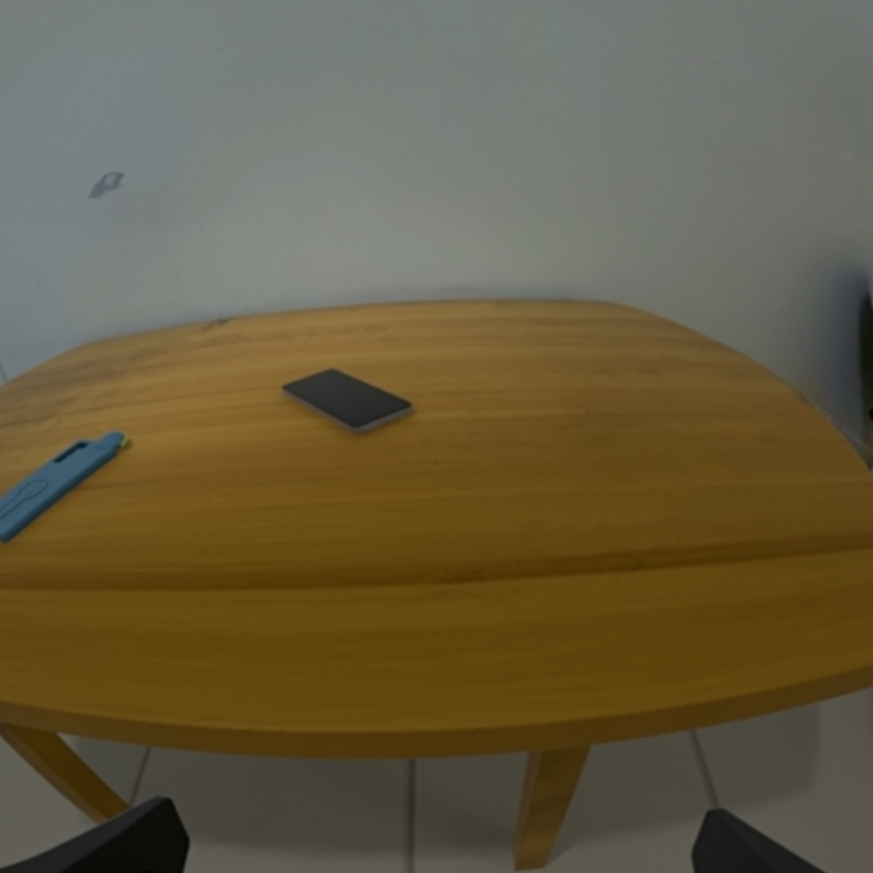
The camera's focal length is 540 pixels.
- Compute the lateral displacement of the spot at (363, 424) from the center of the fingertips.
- Left by 9.3 cm.
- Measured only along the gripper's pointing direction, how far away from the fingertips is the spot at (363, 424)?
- 43.9 cm.
